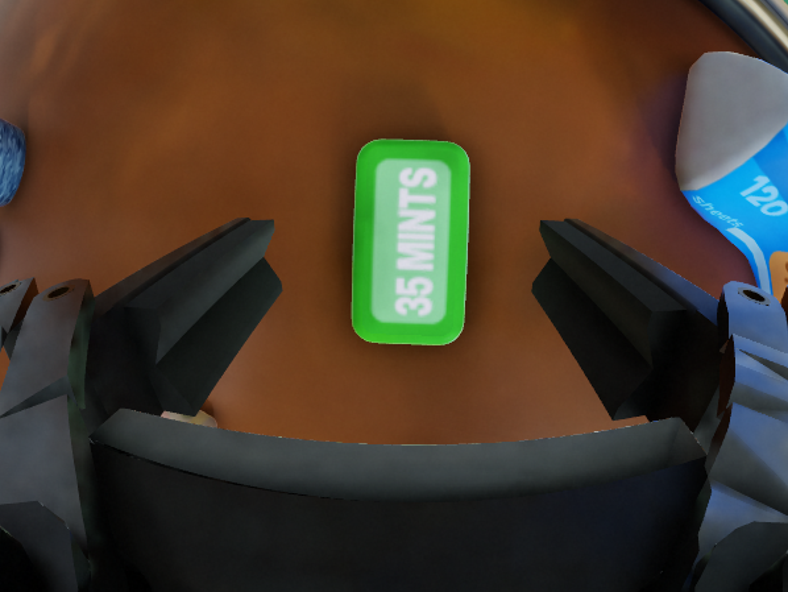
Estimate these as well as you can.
Of point (724, 201) and the small green block near (397, 203), which is nearer to your fingertips?

the small green block near (397, 203)

Ignoring left-right and up-down, how far ahead of the fingers along the tool axis is point (434, 190)?

3.2 cm

How far is point (434, 190) laterally from where the fingertips are?

right: 1.0 cm

Find the gripper displacement, left-right and up-down in the camera view, that aligns it with point (758, 107).

right: 14.9 cm, up: 6.4 cm

Point (758, 107): still ahead of the fingertips after they advance 2 cm in the direction they face?

no

